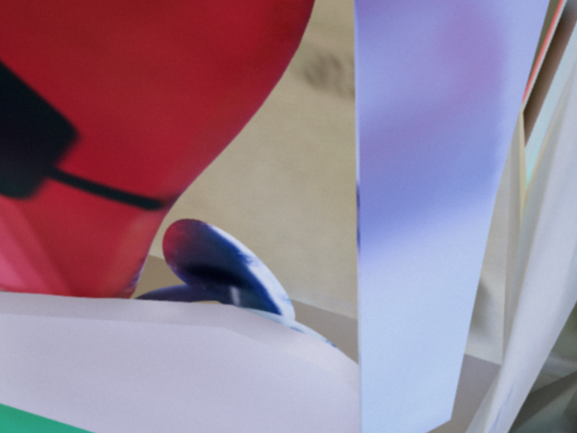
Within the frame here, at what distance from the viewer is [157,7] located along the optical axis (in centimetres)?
40.8

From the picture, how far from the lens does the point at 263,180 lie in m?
0.583

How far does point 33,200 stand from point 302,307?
0.108m

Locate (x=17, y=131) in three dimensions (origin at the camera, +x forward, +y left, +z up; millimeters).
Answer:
(468, 75, 23)

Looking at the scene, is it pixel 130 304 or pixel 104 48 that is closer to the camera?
pixel 104 48

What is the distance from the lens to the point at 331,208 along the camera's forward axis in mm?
581

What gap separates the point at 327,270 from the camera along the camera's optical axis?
56.6 centimetres

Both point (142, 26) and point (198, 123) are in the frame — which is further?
point (198, 123)

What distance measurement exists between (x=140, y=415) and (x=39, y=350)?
0.044 metres

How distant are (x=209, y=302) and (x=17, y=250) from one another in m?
0.076

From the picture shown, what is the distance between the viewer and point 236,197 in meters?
0.577

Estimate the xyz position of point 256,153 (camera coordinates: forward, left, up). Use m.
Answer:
(0.589, 0.011, 0.022)

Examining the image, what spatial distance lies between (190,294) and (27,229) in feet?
0.175

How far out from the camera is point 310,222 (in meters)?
0.576

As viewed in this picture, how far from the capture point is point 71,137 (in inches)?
18.22

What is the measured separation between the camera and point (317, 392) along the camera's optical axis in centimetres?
53.0

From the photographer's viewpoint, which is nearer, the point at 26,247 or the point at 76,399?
the point at 26,247
